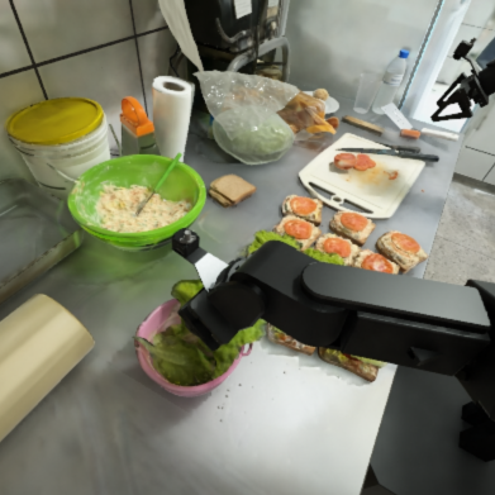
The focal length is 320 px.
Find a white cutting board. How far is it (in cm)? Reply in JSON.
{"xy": [369, 191], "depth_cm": 87.8}
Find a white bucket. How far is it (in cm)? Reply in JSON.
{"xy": [86, 151], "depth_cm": 66.1}
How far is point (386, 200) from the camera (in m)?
0.857
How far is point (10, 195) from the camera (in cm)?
73.6
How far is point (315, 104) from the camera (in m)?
1.036
